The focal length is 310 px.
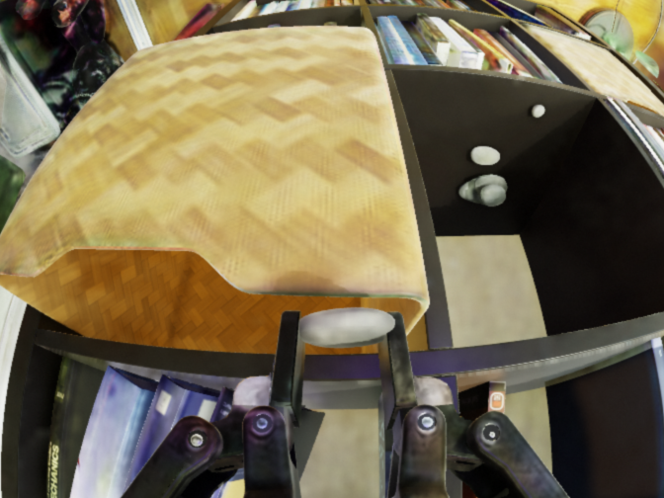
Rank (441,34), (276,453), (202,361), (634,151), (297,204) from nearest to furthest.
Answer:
(276,453)
(297,204)
(202,361)
(634,151)
(441,34)

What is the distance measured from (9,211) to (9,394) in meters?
0.68

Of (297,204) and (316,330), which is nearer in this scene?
(316,330)

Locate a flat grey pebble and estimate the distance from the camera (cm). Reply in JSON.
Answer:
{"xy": [359, 334], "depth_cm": 9.6}

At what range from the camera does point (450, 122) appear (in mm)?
408

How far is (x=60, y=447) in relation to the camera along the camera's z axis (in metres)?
0.16

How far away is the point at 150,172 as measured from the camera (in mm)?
161

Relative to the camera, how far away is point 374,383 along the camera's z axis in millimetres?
178

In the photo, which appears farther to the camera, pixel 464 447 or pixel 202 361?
pixel 202 361

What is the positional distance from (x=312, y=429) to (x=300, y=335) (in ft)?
0.98

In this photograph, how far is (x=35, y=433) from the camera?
156mm

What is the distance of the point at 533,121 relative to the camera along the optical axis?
15.12 inches

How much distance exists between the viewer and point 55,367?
0.21m

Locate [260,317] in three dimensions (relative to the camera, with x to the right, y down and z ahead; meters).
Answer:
(-0.109, 0.104, 0.456)

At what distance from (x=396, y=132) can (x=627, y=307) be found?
16.61 inches

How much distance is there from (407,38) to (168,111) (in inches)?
17.93

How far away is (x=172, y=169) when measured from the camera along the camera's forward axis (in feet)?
0.53

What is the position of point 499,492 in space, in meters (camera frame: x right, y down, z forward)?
(0.053, 0.076, 0.066)
